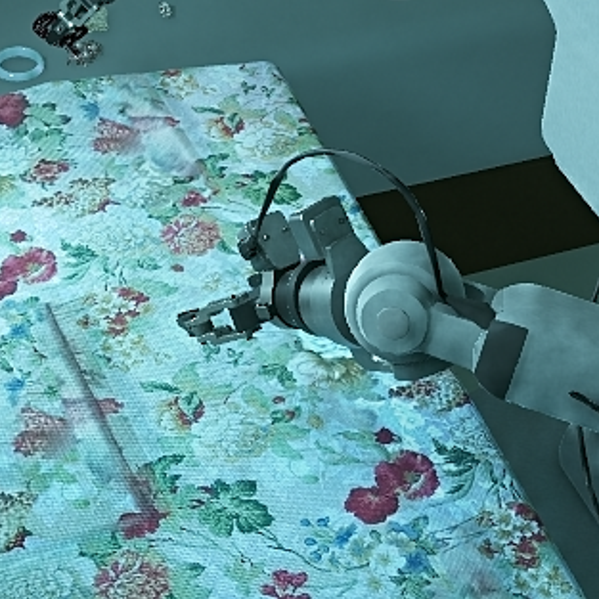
**Question:** What is the depth value of the spot at pixel x=443, y=278, in feet? Answer in JSON.
**Answer:** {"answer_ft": 3.8}

**Question:** So is the spot at pixel x=496, y=404 further from the camera than 14 feet, would you say? Answer in JSON.
**Answer:** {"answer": false}

**Question:** Which object lies further away from the lens, the spot at pixel x=314, y=282 or the spot at pixel x=527, y=490? Answer in JSON.
**Answer:** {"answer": "spot at pixel x=527, y=490"}

**Question:** Looking at this photo, what's the depth of the spot at pixel x=326, y=213, in feet? Answer in JSON.
**Answer:** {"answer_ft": 4.0}

